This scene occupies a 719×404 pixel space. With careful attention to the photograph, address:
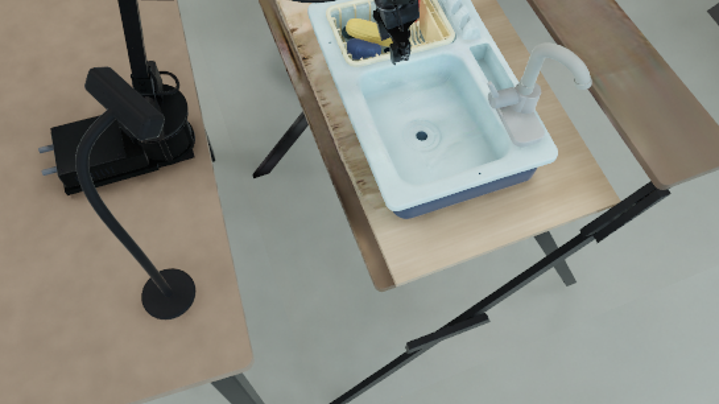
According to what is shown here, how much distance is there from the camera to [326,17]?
1004mm

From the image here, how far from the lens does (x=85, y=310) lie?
0.892 m

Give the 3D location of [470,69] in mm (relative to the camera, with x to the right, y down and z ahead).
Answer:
(174, -207, 967)

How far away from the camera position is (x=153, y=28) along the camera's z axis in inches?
43.78

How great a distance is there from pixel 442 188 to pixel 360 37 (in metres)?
0.300

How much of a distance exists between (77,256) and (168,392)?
0.786 ft

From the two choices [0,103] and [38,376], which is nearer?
[38,376]

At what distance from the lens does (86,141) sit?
620 millimetres

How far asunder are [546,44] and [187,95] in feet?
1.918

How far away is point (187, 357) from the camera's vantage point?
86.5 cm

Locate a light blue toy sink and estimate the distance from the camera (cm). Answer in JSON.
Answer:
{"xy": [475, 127], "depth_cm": 98.0}

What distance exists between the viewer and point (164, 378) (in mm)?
853

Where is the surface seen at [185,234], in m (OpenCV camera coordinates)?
(-0.253, 0.046, 0.942)

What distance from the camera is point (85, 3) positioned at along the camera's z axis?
1134mm

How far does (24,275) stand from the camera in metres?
0.913

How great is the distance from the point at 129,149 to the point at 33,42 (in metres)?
0.325

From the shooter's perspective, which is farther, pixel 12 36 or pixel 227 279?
pixel 12 36

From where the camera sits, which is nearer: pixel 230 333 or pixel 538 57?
pixel 538 57
